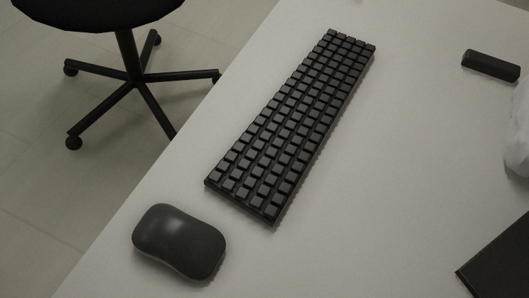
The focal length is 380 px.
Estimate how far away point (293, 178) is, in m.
0.460
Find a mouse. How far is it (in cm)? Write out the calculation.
Position in the image: (178, 250)
Edge pixels: (140, 220), (218, 262)
Size in pixels = √((218 − 140)² + (262 − 220)²) = 89 px
Physical size ≈ 9.6 cm
Distance from the camera = focal length × physical size ÷ size in pixels = 380 × 9.6 ÷ 89 = 41.0 cm
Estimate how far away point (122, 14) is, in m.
0.906
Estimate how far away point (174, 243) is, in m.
0.391
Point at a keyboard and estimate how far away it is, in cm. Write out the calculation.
Position in the image: (277, 133)
Edge pixels: (267, 104), (325, 137)
Size in pixels = √((325 − 267)² + (137 − 104)²) = 67 px
Physical size ≈ 9.1 cm
Distance from the camera = focal length × physical size ÷ size in pixels = 380 × 9.1 ÷ 67 = 51.6 cm
